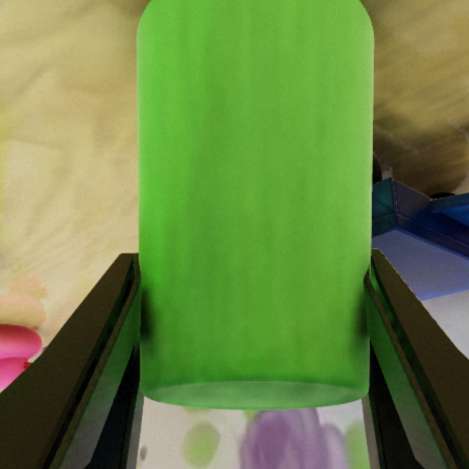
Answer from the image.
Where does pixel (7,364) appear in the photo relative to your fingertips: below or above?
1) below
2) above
1
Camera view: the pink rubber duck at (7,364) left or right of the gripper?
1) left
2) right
1
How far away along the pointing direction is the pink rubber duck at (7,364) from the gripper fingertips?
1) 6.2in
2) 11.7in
1
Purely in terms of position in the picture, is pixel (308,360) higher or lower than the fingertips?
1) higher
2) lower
2
